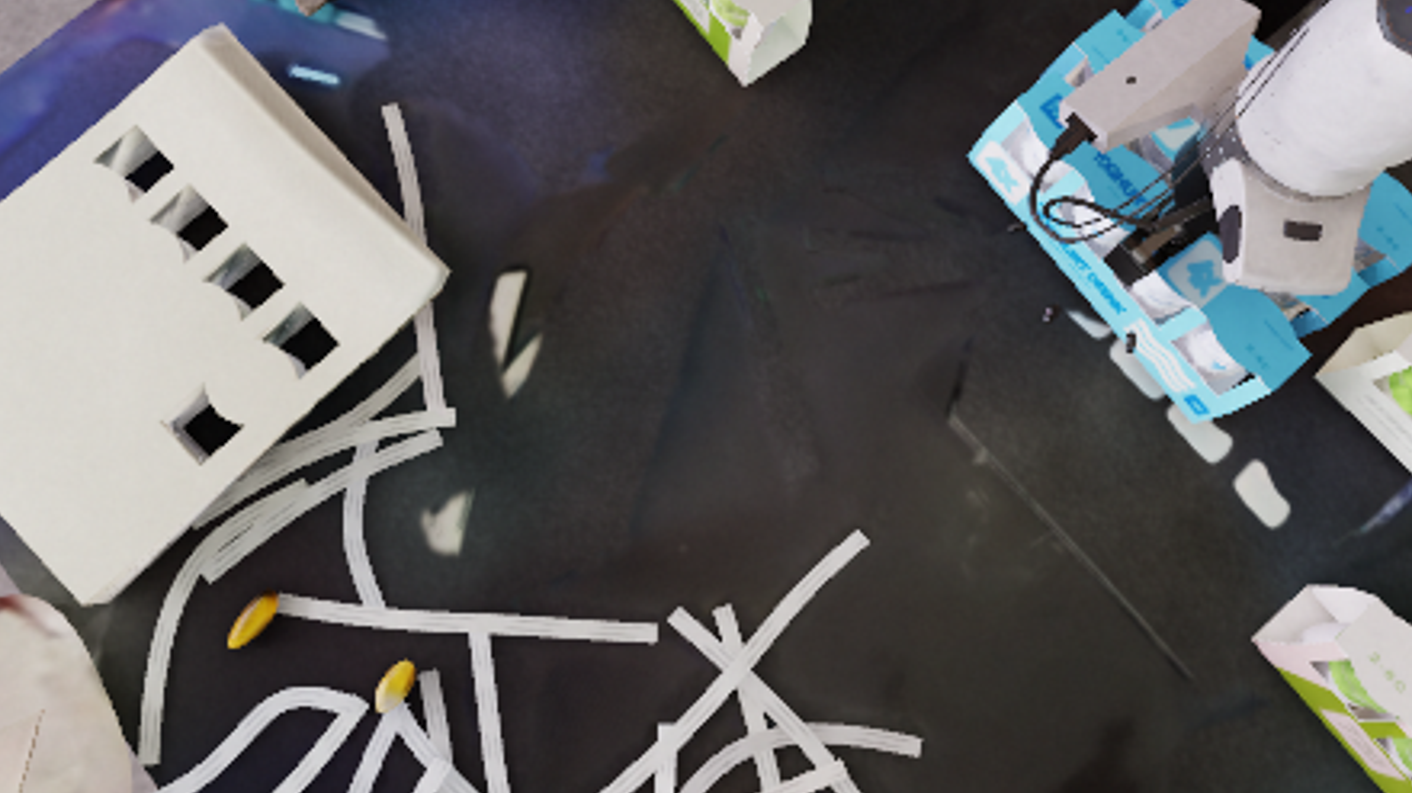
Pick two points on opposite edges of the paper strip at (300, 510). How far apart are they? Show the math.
Actual size ≈ 19.0 cm
Opposite edges: (199, 571), (435, 430)
Size in the image = √((435 − 199)² + (571 − 430)²) = 275 px
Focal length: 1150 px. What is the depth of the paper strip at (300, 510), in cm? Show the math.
Depth = focal length × actual size / size in the image = 1150 × 19.0 / 275 = 79.5 cm
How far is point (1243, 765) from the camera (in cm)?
83.0
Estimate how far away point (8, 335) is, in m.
0.813
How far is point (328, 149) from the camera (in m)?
0.838
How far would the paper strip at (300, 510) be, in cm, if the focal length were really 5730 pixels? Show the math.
Depth = focal length × actual size / size in the image = 5730 × 19.0 / 275 = 395.9 cm
